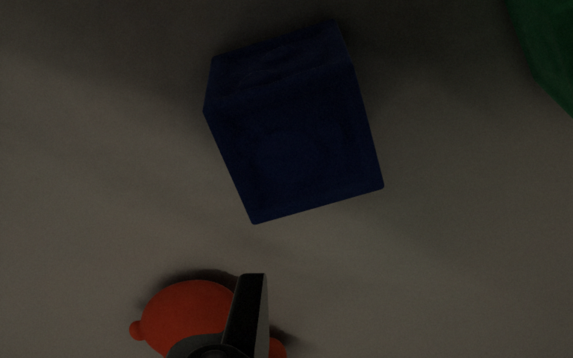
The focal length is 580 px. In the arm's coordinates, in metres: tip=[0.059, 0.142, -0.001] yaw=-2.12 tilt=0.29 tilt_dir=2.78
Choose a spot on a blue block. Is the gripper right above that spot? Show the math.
Blue block: pixel (283, 145)
Where the gripper would land: (380, 170)
Gap right in the picture ≈ -0.036 m
Gap up in the picture ≈ 0.013 m
Picture right, in the arm's axes = (cos(yaw), sin(yaw)) = (cos(-2.12), sin(-2.12)) = (-0.522, -0.853)
Picture up, in the arm's axes = (-sin(yaw), cos(yaw)) = (0.853, -0.522)
Move = gap right · picture right + gap up · picture up = -0.036 · (-0.522, -0.853) + 0.013 · (0.853, -0.522) = (0.030, 0.024) m
Target = tip + move = (0.059, 0.142) + (0.030, 0.024) = (0.089, 0.166) m
Length of the move = √(0.030² + 0.024²) = 0.038 m
Lined up (within 0.02 m)? 0.038 ≥ 0.02, so no
